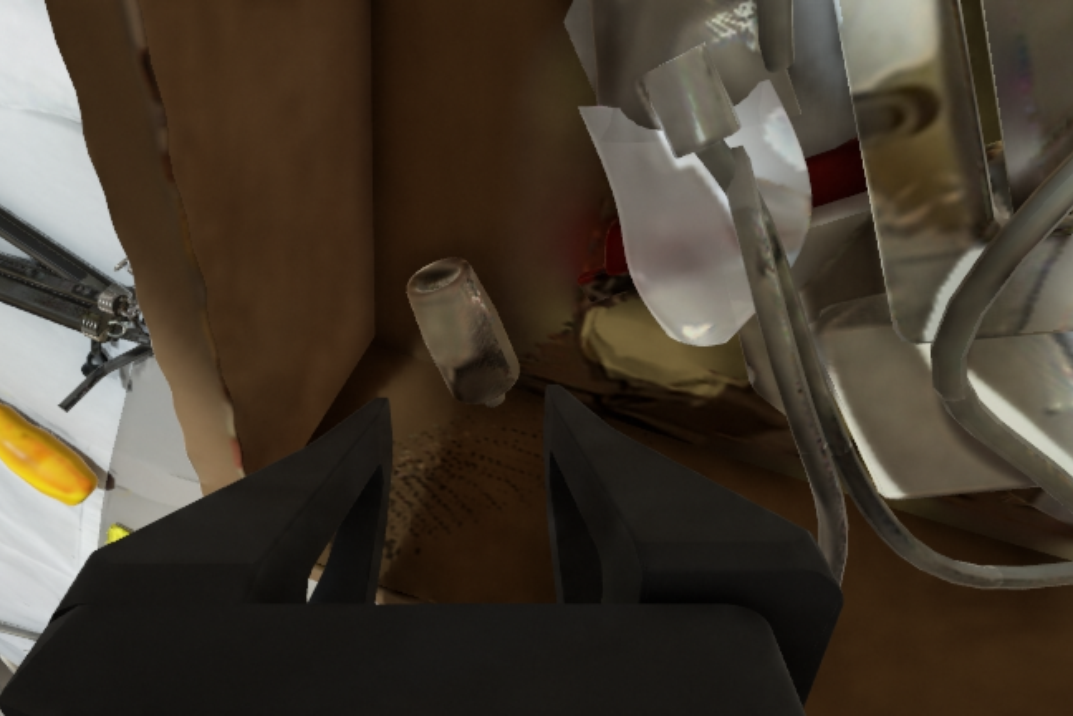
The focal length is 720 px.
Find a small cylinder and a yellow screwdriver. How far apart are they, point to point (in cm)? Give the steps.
Small cylinder: at (454, 302), depth ≈ 15.8 cm
Yellow screwdriver: at (58, 483), depth ≈ 28.2 cm
Offset across the image ≈ 17.3 cm
Depth offset = 28.2 − 15.8 = 12.4 cm
Total distance = √(offset across the image² + depth offset²) = √(17.3² + 12.4²) = 21.3 cm
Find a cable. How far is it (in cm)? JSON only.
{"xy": [1009, 257], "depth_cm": 8.9}
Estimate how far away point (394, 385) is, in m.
0.188
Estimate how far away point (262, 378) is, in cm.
13.6
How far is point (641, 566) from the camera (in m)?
0.069
